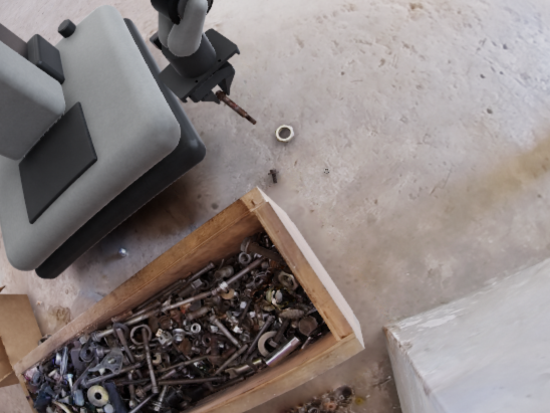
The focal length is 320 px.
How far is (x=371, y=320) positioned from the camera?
1.711 ft

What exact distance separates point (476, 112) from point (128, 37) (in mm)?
734

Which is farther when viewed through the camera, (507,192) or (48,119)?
(507,192)

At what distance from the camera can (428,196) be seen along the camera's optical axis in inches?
21.46

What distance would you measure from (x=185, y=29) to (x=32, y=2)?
162.0 cm

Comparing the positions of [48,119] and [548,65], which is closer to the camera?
[48,119]

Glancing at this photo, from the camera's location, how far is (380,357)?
0.502 metres

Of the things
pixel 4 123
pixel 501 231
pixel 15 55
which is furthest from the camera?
pixel 501 231

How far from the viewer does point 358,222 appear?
0.562 meters

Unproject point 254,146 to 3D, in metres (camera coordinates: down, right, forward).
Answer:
(-0.121, -0.041, 0.636)

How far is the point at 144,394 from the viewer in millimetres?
428

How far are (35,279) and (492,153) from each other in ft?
3.808

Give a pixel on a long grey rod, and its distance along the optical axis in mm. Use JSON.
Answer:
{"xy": [253, 265], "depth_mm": 489}

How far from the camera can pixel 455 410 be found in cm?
15.7

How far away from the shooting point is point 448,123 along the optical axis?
1.843ft

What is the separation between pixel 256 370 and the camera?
450mm

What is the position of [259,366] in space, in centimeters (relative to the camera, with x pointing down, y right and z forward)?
(25.5, -2.5, 46.9)

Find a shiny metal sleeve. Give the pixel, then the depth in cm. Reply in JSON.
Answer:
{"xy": [269, 360], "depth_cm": 44.1}

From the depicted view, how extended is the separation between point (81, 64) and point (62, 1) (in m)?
0.905
